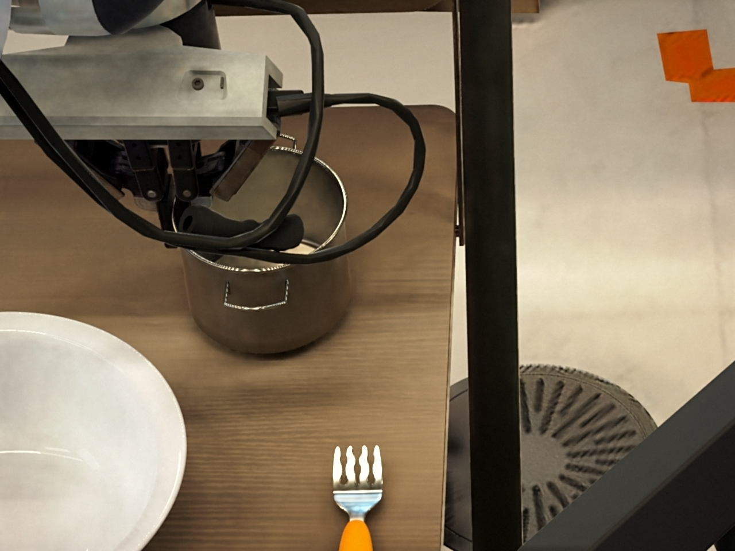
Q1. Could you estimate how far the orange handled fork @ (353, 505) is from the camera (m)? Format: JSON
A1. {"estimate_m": 1.50}

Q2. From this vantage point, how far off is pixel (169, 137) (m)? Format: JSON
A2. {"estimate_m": 1.40}

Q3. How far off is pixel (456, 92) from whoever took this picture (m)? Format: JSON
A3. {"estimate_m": 1.64}

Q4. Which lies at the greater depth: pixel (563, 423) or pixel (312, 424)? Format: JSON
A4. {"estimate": "pixel (563, 423)"}

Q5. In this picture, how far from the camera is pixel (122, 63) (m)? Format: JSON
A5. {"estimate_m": 1.40}

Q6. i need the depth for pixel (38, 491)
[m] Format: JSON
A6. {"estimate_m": 1.53}

